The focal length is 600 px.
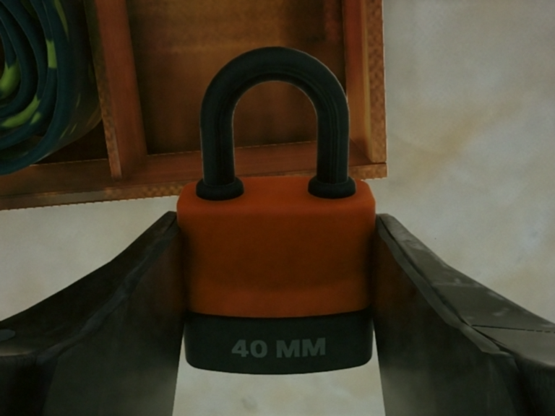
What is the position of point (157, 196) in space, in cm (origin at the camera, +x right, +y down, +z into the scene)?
(-3.9, -0.4, 19.8)

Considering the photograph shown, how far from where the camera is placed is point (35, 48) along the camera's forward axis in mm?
174

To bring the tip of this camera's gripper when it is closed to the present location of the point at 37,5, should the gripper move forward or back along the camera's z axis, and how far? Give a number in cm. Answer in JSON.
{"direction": "forward", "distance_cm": 2.8}

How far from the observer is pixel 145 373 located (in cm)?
10.2

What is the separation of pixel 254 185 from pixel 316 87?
2.9cm

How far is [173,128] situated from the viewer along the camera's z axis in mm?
241

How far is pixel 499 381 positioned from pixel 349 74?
0.594 ft

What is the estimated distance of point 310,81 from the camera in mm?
124

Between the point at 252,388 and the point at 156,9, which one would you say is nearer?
the point at 156,9

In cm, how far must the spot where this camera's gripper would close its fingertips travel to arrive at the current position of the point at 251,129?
10.7

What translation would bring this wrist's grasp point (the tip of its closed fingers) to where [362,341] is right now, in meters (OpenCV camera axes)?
(0.020, 0.031, 0.001)

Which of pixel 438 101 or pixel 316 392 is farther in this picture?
pixel 316 392

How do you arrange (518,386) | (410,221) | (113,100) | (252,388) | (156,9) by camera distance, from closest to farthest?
(518,386) < (113,100) < (156,9) < (410,221) < (252,388)

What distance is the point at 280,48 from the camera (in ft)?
0.406

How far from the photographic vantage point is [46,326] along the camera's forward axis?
79 millimetres

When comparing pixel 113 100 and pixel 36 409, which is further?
pixel 113 100

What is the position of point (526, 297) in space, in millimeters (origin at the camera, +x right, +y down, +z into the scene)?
(114, 41, 274)

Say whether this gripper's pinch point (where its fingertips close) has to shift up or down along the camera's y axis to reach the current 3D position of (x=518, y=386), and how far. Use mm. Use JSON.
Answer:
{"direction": "down", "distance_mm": 18}

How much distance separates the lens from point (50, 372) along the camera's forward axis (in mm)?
64

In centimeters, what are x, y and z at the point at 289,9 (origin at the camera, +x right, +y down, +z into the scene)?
(0.5, -7.6, 23.0)

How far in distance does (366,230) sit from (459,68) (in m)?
0.140

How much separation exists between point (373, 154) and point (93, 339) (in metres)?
0.136

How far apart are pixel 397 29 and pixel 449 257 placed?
0.332ft

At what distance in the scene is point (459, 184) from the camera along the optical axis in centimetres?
25.8

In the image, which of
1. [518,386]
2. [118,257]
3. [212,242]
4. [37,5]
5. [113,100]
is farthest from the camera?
[113,100]

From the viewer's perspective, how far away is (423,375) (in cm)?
9.3

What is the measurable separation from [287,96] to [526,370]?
0.622 ft
